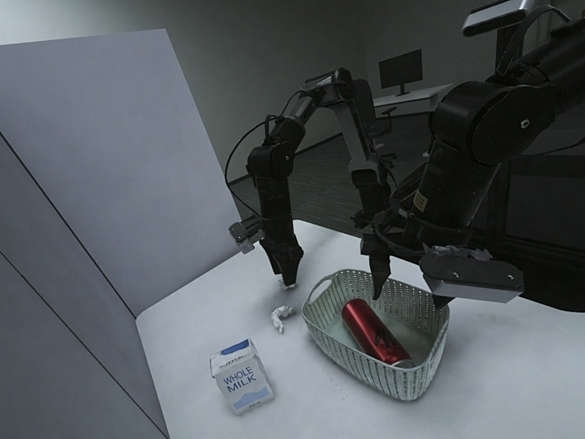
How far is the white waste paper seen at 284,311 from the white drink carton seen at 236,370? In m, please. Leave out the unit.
0.191
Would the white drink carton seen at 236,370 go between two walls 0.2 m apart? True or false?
true
